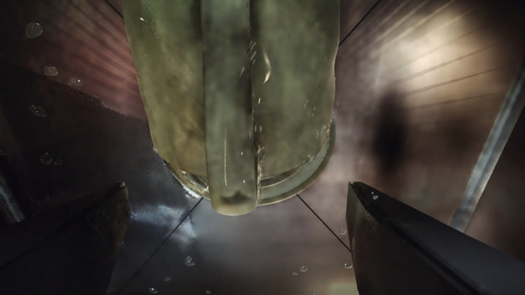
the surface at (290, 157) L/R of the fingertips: right
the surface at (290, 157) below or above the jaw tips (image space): above
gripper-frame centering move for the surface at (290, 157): 17 millimeters right, 14 millimeters down
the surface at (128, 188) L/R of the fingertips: left
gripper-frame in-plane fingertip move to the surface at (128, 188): 89 millimeters left, 79 millimeters down
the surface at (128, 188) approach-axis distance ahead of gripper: 163 millimeters
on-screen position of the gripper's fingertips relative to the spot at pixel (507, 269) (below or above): above
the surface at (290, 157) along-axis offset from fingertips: 64 millimeters
